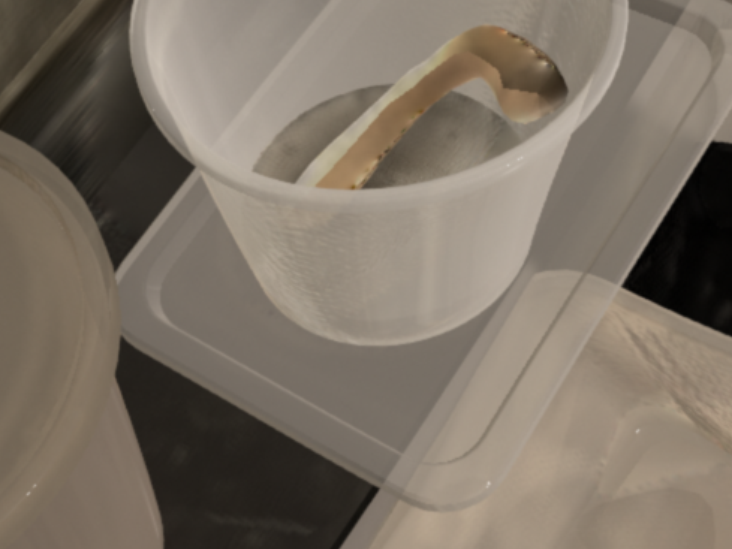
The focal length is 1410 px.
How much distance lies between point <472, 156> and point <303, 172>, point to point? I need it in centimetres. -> My estimate is 4.7cm.
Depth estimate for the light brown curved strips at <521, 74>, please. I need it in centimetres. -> That's 33.2cm.
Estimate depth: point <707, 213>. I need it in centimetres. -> 51.3cm or so.
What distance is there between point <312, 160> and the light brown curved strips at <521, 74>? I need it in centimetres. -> It's about 8.4cm.
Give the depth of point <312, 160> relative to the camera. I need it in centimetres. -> 39.6cm or so.
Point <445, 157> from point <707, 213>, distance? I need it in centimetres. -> Somewhere around 15.8cm.
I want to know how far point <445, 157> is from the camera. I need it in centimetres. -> I'd say 39.3cm.
